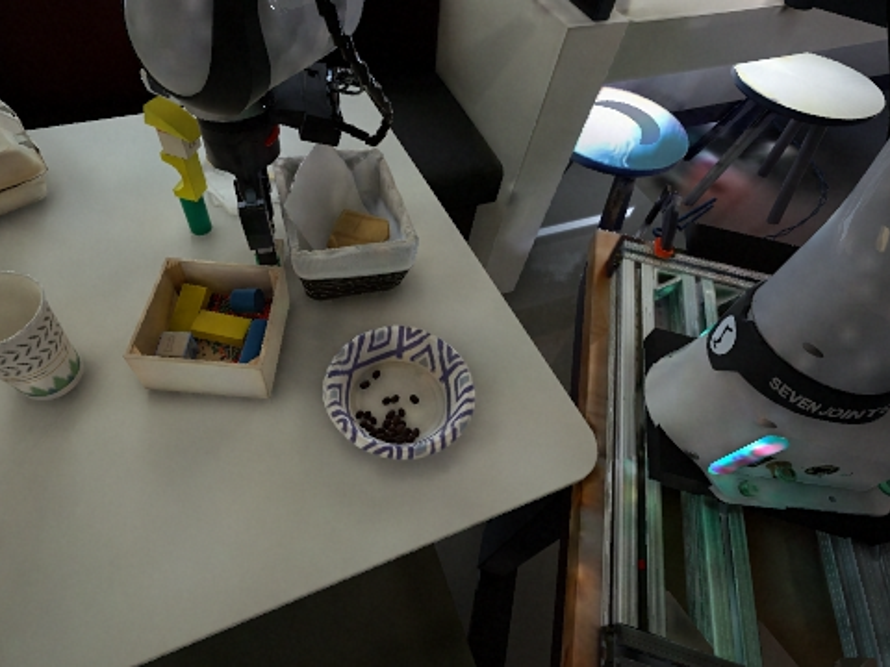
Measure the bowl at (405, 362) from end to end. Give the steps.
Physical span ≈ 15.1 cm
Endpoints: (323, 392), (474, 392)
Span in pixels = 474 - 323 = 151 px
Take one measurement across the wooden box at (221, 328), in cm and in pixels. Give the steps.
Physical span ≈ 14.3 cm
Endpoints: (139, 321), (283, 334)
Span in pixels = √((283 - 139)² + (334 - 321)²) = 145 px
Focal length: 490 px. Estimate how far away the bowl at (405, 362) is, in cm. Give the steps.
Depth = focal length · physical span / span in pixels = 490 · 15.1 / 151 = 49.0 cm
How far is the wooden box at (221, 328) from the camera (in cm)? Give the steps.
Depth = focal length · physical span / span in pixels = 490 · 14.3 / 145 = 48.3 cm
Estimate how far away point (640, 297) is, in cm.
61.3
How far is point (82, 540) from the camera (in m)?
0.425
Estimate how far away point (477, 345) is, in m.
0.568
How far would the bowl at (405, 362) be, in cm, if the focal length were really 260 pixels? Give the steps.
Depth = focal length · physical span / span in pixels = 260 · 15.1 / 151 = 26.0 cm
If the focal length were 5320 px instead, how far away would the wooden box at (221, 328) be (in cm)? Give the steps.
Depth = focal length · physical span / span in pixels = 5320 · 14.3 / 145 = 524.7 cm
